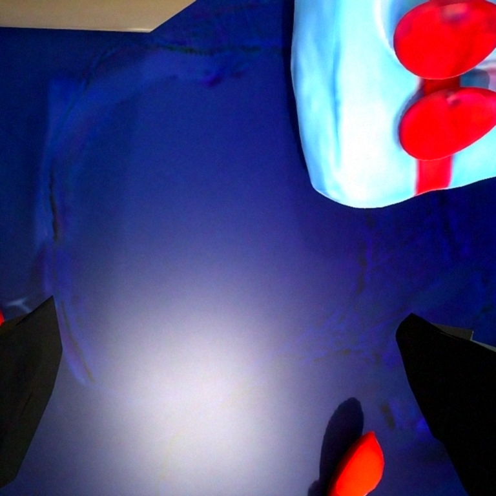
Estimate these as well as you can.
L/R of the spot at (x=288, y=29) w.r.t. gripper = Right
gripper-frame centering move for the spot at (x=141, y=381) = Left 89 millimeters and down 220 millimeters
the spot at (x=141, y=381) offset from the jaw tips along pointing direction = 316 millimeters
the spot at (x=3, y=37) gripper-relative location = Left 165 millimeters, up 51 millimeters and forward 318 millimeters
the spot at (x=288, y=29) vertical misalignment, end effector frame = Up 55 millimeters
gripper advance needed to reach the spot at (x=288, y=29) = 378 millimeters
